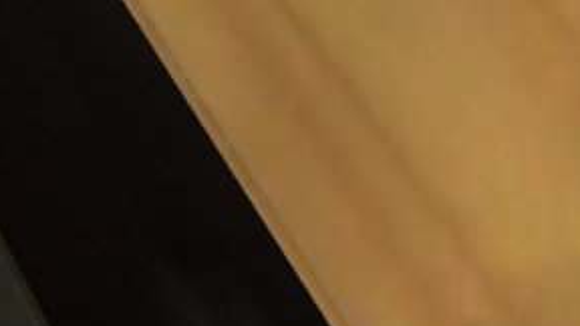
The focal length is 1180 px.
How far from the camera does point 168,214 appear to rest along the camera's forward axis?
0.346 metres

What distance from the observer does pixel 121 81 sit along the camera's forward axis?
385 millimetres

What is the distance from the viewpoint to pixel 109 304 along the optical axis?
0.935ft

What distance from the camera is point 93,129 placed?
344 mm

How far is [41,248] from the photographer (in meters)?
0.277

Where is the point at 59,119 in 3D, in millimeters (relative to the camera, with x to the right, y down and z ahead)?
(-65, -12, 331)

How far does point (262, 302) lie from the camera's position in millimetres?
357

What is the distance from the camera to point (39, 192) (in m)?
0.294

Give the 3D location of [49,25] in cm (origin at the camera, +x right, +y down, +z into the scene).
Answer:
(-7.5, -4.3, 36.9)

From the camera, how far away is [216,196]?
1.261ft

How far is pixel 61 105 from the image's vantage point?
0.338 metres

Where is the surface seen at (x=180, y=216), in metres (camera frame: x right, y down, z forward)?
(-0.033, 0.016, 0.352)
